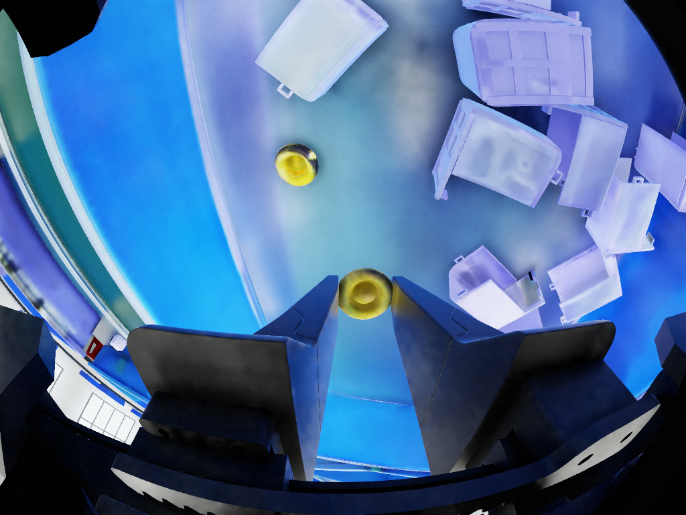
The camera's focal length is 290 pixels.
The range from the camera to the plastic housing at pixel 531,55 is 0.055m.
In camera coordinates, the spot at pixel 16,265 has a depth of 0.246m.
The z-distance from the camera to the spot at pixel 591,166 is 0.078m.
